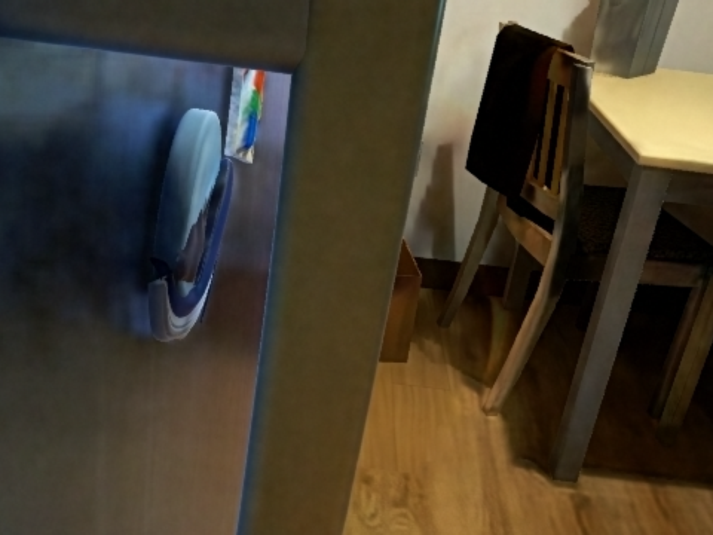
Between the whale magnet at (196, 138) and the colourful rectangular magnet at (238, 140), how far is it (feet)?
The actual distance between the colourful rectangular magnet at (238, 140) and the whale magnet at (196, 138) is close to 0.4 feet.
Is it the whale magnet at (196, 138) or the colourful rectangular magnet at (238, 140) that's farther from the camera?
Of the whale magnet at (196, 138) and the colourful rectangular magnet at (238, 140), the one sitting further away is the colourful rectangular magnet.
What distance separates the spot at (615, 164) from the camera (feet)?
Along the camera's viewing axis, the spot at (615, 164) is 5.9 feet out.
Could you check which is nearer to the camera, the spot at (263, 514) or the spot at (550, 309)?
Measured from the camera, the closer of the spot at (263, 514) and the spot at (550, 309) is the spot at (263, 514).
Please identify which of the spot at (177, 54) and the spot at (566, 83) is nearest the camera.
Between the spot at (177, 54) and the spot at (566, 83), the one that comes first in depth is the spot at (177, 54).
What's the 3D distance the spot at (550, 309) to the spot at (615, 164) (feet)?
The real-world distance between the spot at (550, 309) and the spot at (615, 164) is approximately 1.2 feet.
